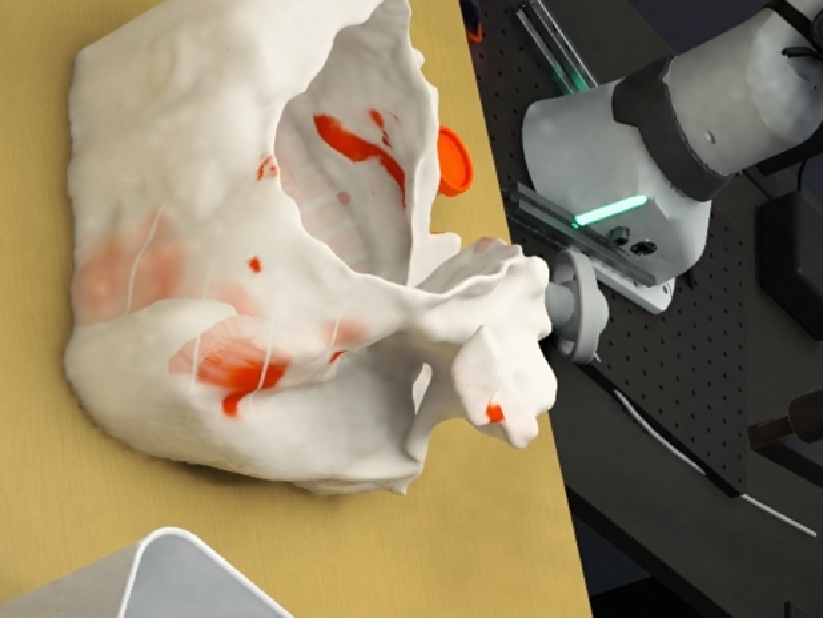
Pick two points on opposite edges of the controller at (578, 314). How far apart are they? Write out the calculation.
Physical size: about 9.2 cm
Edges: (561, 251), (591, 359)
Size in pixels = sqrt((591 - 561)^2 + (359 - 251)^2) = 112 px
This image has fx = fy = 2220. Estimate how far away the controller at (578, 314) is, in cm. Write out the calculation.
Depth = focal length * physical size / size in pixels = 2220 * 9.2 / 112 = 182.4 cm
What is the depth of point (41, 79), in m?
1.308
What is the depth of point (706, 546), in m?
1.945
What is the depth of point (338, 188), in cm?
151.0
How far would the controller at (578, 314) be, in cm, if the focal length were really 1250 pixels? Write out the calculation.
Depth = focal length * physical size / size in pixels = 1250 * 9.2 / 112 = 102.7 cm
